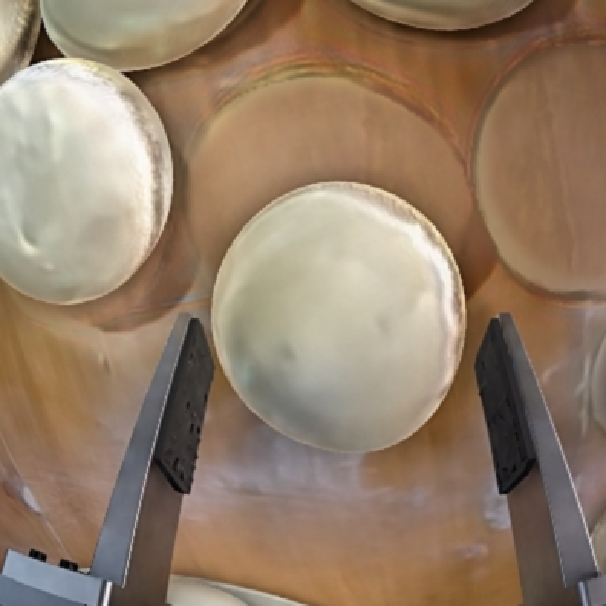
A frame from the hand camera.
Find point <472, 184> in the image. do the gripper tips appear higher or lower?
lower
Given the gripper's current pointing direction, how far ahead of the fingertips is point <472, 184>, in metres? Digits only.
0.067
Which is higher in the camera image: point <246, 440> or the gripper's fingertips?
the gripper's fingertips
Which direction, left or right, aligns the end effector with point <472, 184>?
right
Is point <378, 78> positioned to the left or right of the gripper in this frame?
right
